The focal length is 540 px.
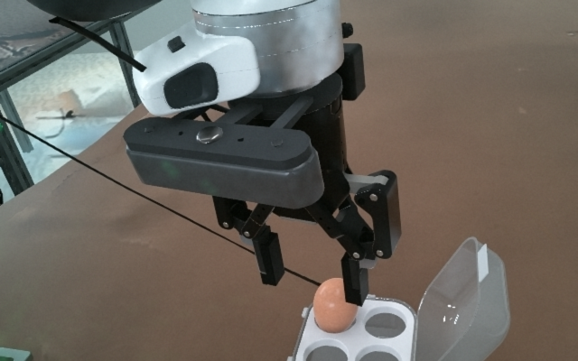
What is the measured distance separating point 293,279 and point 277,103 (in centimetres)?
31.6

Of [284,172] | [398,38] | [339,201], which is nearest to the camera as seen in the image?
[284,172]

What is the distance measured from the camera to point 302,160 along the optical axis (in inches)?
10.64

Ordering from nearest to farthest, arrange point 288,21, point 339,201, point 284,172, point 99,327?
1. point 284,172
2. point 288,21
3. point 339,201
4. point 99,327

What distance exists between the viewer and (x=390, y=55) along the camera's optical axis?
1164mm

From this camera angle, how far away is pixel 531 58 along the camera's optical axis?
3.416 feet

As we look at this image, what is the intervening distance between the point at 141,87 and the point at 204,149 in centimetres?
5.3

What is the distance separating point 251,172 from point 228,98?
56 mm

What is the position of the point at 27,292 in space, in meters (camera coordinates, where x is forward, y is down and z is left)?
(0.660, 0.136, 0.317)

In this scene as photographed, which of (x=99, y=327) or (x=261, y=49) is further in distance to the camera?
(x=99, y=327)

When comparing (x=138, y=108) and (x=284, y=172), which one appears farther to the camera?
(x=138, y=108)

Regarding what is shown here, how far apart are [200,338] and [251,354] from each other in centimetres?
6.0

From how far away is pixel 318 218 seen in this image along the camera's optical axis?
0.386 m

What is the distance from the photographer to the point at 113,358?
550 mm

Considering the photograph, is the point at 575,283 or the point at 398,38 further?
the point at 398,38

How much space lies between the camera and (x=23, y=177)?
54.74 inches

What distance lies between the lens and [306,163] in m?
0.272

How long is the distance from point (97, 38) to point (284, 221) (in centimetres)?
44.1

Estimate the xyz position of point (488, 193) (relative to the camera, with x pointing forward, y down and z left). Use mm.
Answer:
(694, 17, -254)

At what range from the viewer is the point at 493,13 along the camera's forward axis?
1.304m

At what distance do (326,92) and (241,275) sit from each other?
34.1cm

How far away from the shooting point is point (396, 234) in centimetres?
38.5

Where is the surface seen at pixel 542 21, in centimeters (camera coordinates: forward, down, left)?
(120.7, -35.3, -56.1)
